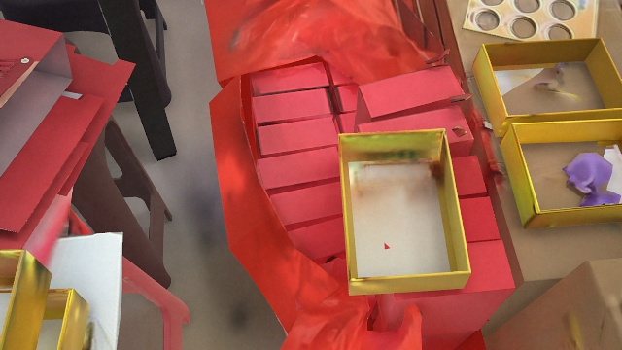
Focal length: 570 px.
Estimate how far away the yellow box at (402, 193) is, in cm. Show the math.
True size ≈ 18.0 cm
Edges: (398, 131), (410, 291)
Size in pixels = sqrt((410 - 398)^2 + (291 - 131)^2) = 160 px
Depth = focal length * true size / size in pixels = 570 * 18.0 / 160 = 64.1 cm
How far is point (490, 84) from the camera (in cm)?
75.1
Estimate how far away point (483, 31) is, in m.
0.849
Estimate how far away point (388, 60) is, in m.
0.903
